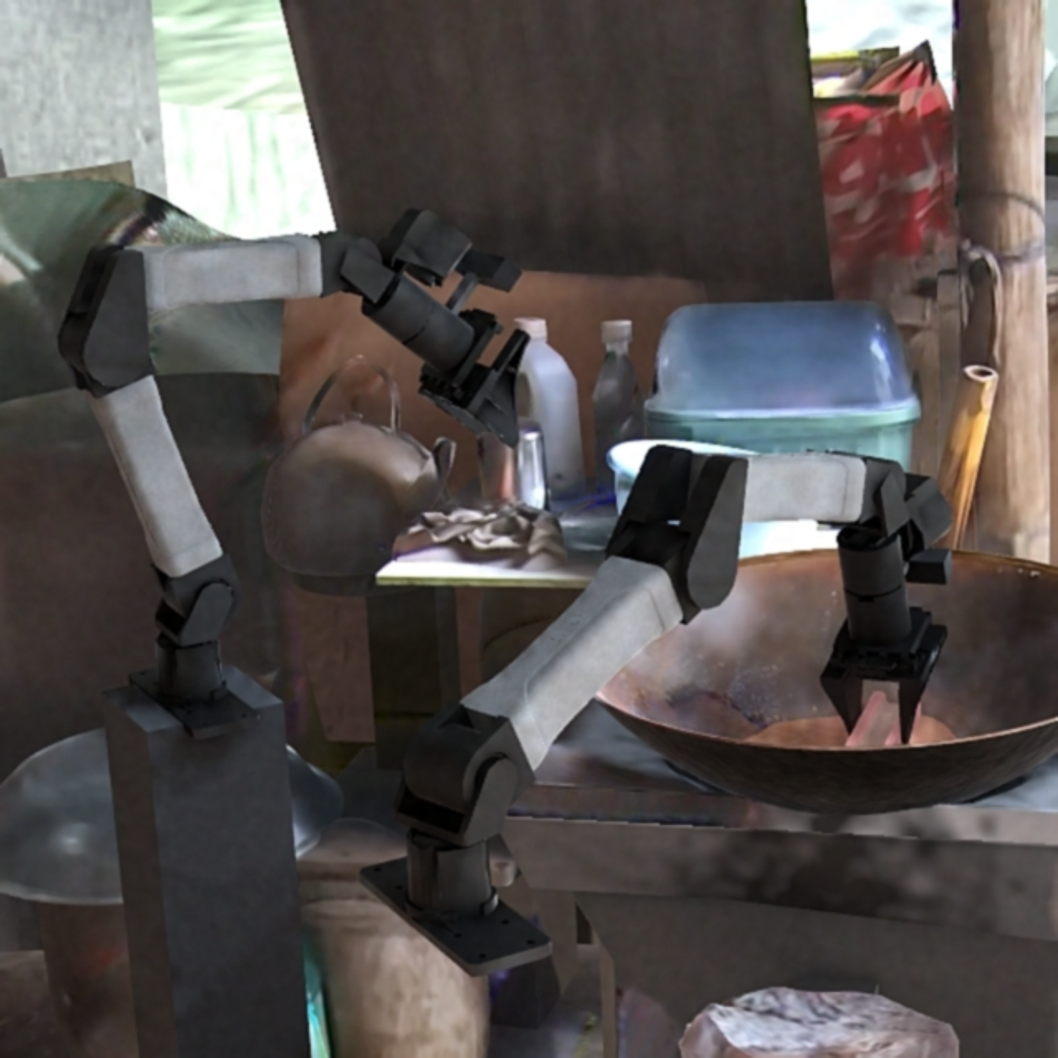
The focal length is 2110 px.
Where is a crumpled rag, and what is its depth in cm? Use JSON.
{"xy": [443, 533], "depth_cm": 251.6}
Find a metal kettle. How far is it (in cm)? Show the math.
Pixel: (301, 514)
Opposite edges: (271, 557), (399, 428)
Size in the image = sqrt((399 - 271)^2 + (557 - 428)^2) = 182 px
Actual size ≈ 23.9 cm
Distance = focal length * actual size / size in the image = 2110 * 23.9 / 182 = 277.1 cm
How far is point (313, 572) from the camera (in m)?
2.730
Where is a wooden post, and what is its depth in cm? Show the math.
Pixel: (992, 199)
Opposite edges: (959, 283), (1046, 282)
Size in the image = sqrt((1046 - 959)^2 + (283 - 282)^2) = 87 px
Actual size ≈ 10.2 cm
Distance = focal length * actual size / size in the image = 2110 * 10.2 / 87 = 247.4 cm
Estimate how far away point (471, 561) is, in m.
2.482
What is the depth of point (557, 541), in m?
2.443
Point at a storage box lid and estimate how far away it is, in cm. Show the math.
Pixel: (825, 377)
Opposite edges: (655, 363), (907, 353)
Size in the image = sqrt((907 - 655)^2 + (363 - 353)^2) = 252 px
Actual size ≈ 30.5 cm
Distance = focal length * actual size / size in the image = 2110 * 30.5 / 252 = 255.4 cm
